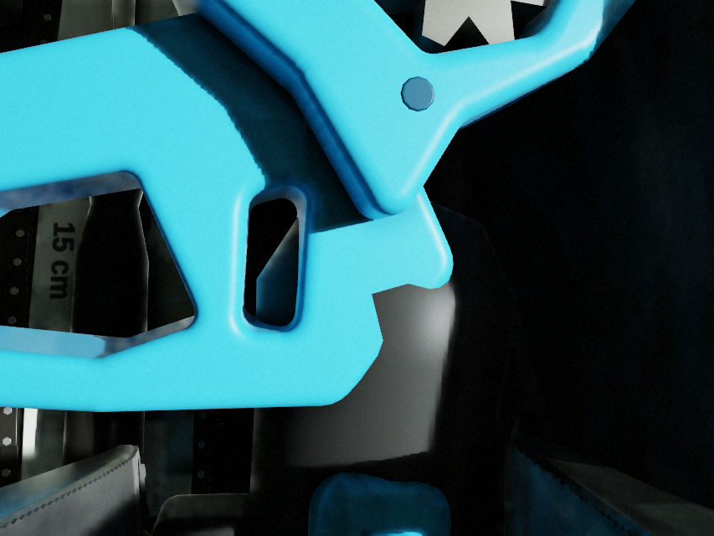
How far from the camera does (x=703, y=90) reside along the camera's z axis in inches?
3.31

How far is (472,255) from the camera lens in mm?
95

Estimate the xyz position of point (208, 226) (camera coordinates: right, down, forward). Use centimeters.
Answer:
(-1.9, -0.5, 8.5)

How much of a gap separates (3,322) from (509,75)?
0.12 meters

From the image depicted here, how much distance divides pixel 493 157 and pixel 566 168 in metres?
0.04

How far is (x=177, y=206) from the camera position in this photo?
0.08 meters

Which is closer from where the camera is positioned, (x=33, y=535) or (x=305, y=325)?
(x=33, y=535)

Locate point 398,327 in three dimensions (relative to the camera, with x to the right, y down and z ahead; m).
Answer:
(0.006, 0.008, 0.088)

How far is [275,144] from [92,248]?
71mm

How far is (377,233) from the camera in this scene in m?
0.09

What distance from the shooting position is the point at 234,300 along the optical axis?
0.281 feet

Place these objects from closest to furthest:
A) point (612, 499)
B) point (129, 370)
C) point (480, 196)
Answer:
1. point (612, 499)
2. point (129, 370)
3. point (480, 196)

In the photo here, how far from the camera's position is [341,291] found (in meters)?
0.09

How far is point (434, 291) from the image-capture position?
0.09 meters

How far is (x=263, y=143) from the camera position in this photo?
0.09m

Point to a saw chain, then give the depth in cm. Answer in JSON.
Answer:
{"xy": [13, 301], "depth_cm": 14.9}

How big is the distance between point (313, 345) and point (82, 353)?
0.03 m

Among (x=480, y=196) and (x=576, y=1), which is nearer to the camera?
(x=576, y=1)
